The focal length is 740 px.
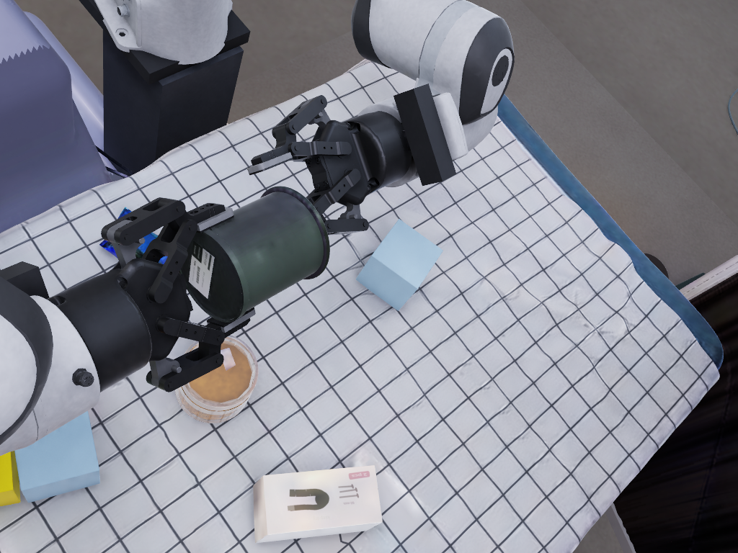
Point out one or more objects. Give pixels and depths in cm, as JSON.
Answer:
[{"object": "light blue cube", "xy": [410, 261], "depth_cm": 92.0}, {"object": "white cardboard box", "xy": [290, 518], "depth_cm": 75.5}, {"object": "dark green round container", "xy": [264, 264], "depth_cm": 58.7}]

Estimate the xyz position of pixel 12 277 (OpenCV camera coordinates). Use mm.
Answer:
(-256, 1, 528)

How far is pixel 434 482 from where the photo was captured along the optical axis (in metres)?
0.88

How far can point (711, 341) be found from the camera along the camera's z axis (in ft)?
3.65

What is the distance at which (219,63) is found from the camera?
41.72 inches

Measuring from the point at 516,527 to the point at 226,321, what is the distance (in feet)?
1.60

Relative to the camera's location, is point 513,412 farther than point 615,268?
No

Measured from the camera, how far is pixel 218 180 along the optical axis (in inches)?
38.07

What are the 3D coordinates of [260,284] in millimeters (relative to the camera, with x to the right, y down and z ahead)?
(-87, 7, 588)

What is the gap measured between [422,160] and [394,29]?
0.16 m

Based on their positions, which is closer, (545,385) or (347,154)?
(347,154)

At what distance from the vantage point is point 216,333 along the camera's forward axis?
60.0 centimetres

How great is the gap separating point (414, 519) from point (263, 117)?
57.3 cm

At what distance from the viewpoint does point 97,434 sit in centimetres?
78.9

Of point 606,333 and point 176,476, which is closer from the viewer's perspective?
point 176,476

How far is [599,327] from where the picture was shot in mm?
1056

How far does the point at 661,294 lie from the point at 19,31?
3.182 feet

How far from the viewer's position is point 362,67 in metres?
1.13
